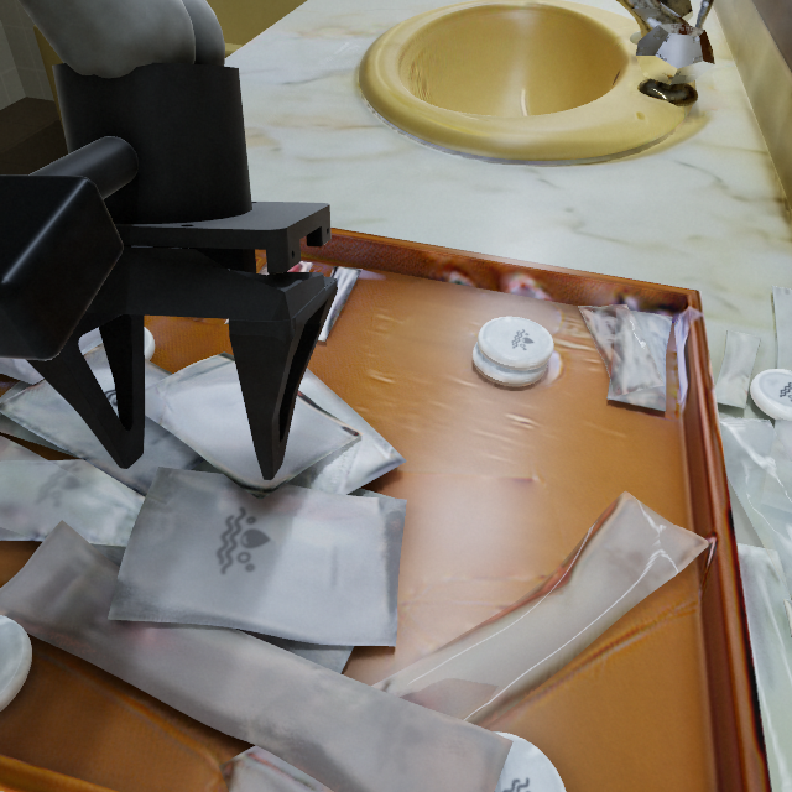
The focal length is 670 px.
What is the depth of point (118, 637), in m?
0.25
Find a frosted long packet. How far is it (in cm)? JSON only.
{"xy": [649, 557], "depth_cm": 28.3}
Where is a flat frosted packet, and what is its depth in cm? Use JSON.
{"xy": [327, 595], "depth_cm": 26.4}
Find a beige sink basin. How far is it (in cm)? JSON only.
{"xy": [525, 58], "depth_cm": 96.5}
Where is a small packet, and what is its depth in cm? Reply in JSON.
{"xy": [740, 357], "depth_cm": 39.8}
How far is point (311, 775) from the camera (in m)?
0.21
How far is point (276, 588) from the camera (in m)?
0.26
